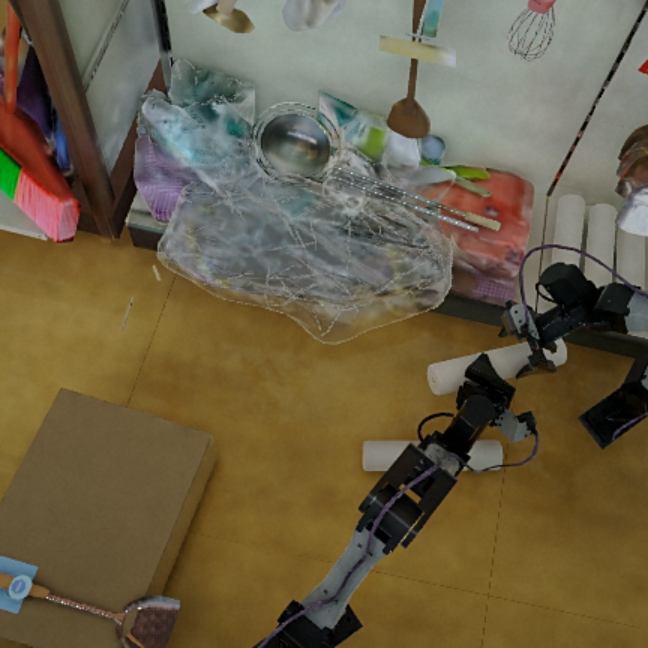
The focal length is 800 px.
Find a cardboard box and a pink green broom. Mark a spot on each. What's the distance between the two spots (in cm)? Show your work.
Cardboard box: at (132, 486), depth ≈ 143.4 cm
Pink green broom: at (30, 177), depth ≈ 160.3 cm
Difference in the image plane ≈ 64.4 cm
Depth difference = 160.3 - 143.4 = 16.9 cm
Straight-line distance = √(difference in the image plane² + depth difference²) = √(64.4² + 16.9²) = 66.6 cm
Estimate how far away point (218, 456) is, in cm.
162.7
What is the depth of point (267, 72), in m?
1.706
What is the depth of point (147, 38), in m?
1.759
